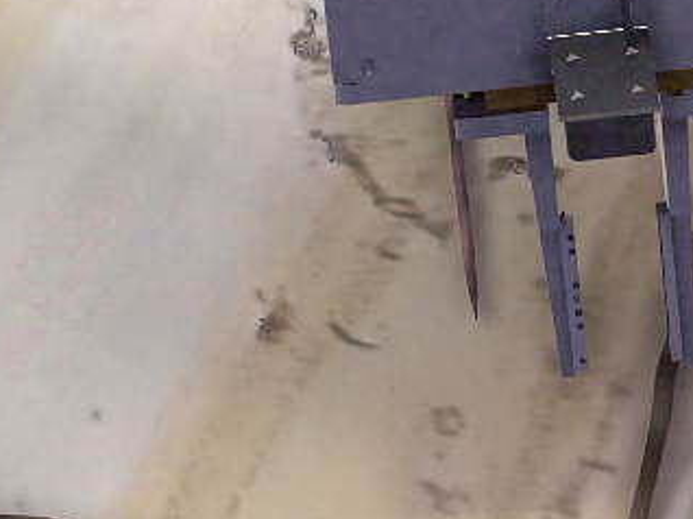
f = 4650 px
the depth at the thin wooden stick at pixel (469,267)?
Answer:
around 1.34 m
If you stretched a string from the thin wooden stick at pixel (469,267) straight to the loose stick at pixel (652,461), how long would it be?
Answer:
around 0.08 m
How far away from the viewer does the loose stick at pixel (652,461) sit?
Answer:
around 1.32 m
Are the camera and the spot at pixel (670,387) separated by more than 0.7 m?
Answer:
yes
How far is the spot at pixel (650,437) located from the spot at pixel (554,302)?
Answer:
around 0.05 m
